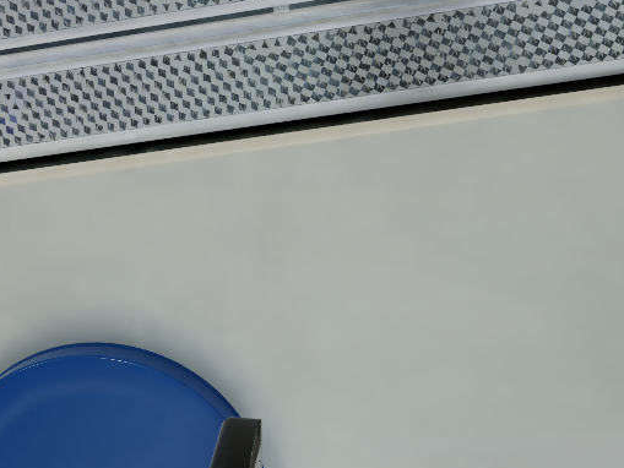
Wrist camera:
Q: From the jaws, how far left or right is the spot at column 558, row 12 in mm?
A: right: 55 millimetres
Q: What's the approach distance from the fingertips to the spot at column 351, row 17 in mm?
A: 197 millimetres
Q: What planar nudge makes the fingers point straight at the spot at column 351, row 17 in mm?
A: left: 25 millimetres, then up: 92 millimetres
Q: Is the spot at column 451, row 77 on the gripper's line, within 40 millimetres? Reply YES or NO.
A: NO
